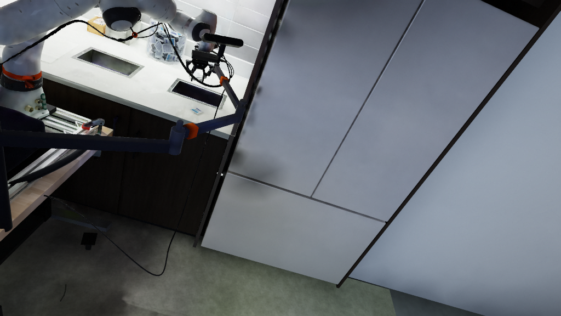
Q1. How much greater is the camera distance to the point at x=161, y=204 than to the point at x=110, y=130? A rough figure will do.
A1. 0.4 m.

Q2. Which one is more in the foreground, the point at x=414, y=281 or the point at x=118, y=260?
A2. The point at x=118, y=260.

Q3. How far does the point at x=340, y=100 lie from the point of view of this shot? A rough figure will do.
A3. 1.4 m.

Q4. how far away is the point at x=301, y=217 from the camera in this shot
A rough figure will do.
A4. 1.8 m.

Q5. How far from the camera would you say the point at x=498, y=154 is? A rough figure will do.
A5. 1.7 m.

